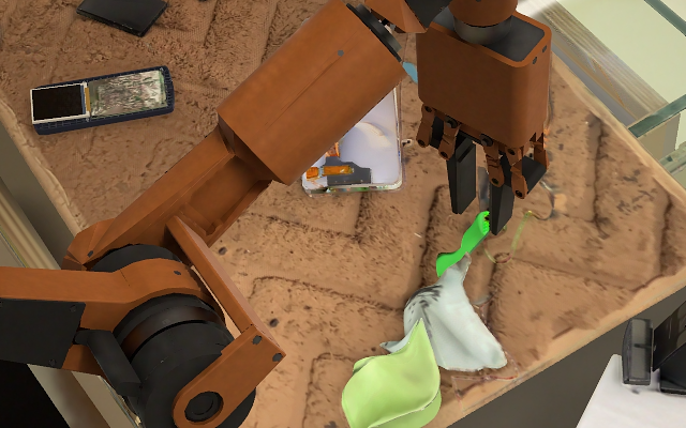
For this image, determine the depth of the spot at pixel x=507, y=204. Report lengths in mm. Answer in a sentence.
The distance from the camera to the spot at pixel x=507, y=204 is 1131 millimeters.
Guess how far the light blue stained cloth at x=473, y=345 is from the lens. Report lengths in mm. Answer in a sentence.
Relative to the camera, the light blue stained cloth at x=473, y=345 sits at a depth of 1110 millimeters.
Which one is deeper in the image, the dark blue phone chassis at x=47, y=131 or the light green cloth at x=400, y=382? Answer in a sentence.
In this photo, of the light green cloth at x=400, y=382 and the dark blue phone chassis at x=47, y=131, the more distant one is the dark blue phone chassis.
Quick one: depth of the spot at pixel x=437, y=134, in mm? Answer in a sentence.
By my estimate, the spot at pixel x=437, y=134 is 1108 millimeters from the camera.
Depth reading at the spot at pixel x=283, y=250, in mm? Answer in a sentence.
Looking through the camera, the spot at pixel x=283, y=250 is about 1180 millimeters away.
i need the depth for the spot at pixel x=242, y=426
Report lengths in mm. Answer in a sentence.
The spot at pixel x=242, y=426 has a depth from the camera of 1095 millimeters.
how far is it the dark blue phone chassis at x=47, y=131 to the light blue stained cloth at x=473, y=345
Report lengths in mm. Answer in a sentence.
The 3D distance between the dark blue phone chassis at x=47, y=131 and the light blue stained cloth at x=473, y=345 comes to 387 millimeters.
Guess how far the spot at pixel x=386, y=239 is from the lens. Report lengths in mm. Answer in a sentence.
The range from the camera to the spot at pixel x=386, y=239 is 1180 millimeters.
